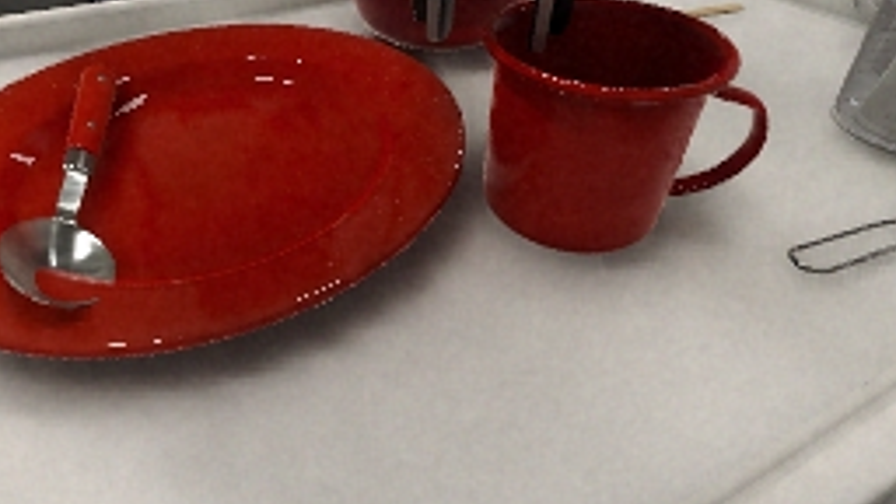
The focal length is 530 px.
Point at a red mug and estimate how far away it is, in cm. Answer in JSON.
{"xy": [579, 131], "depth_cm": 18.3}
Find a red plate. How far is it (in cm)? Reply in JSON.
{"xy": [215, 169], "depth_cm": 26.4}
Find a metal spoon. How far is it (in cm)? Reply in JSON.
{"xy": [22, 246], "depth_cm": 19.8}
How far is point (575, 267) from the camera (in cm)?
21.6
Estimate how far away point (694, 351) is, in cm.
18.4
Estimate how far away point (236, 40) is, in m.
0.349
